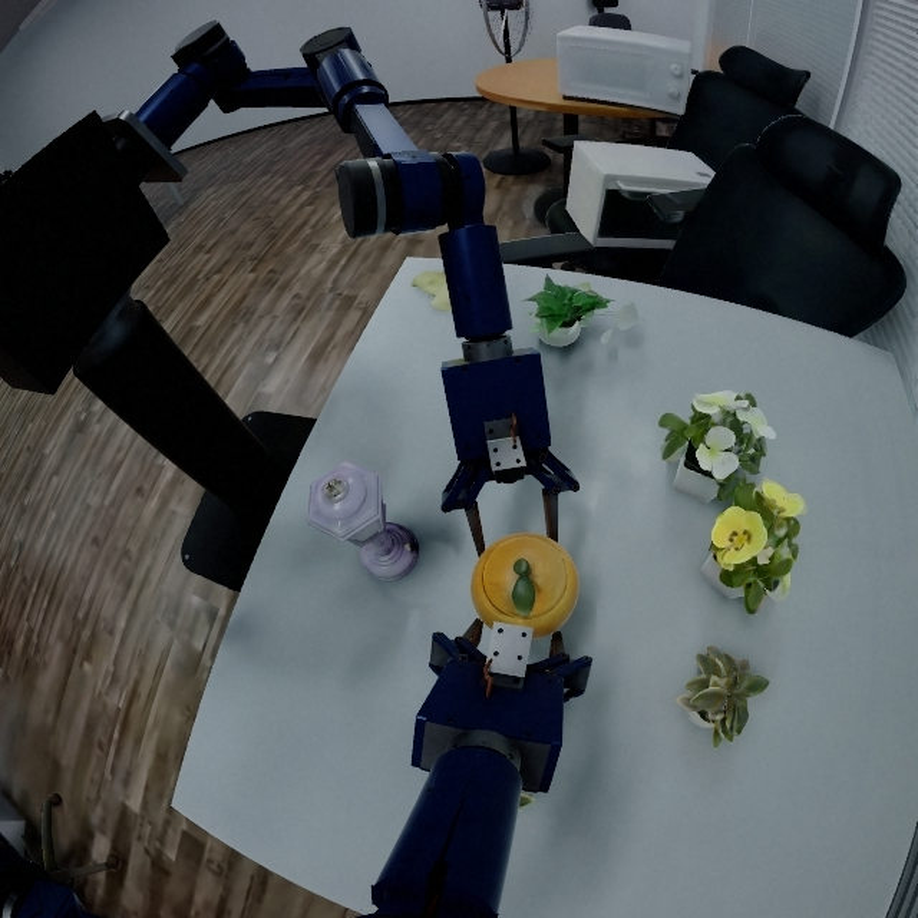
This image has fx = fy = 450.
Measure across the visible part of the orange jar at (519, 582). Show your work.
Physical size ≈ 9.5 cm
Endpoints: (473, 571), (577, 596)
Size in the image = √((577 - 473)² + (596 - 571)²) = 107 px
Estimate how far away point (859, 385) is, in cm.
57.0
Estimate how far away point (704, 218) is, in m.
0.871
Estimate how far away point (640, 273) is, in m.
1.151
